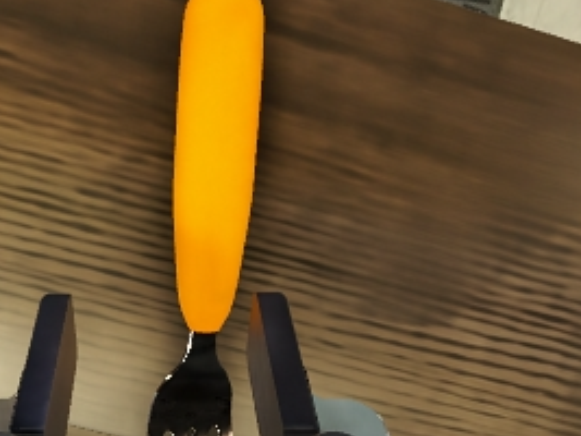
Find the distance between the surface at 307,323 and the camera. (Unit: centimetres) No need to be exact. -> Somewhere near 19 centimetres.
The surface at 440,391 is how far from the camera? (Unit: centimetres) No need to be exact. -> That's 20 centimetres.
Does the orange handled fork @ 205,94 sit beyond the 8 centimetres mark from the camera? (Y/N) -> Y
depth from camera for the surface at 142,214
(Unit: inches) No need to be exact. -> 7 inches, roughly.
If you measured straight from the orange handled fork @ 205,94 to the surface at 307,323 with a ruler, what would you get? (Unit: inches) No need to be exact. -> Somewhere around 3 inches.
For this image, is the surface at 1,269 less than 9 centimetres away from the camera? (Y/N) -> N
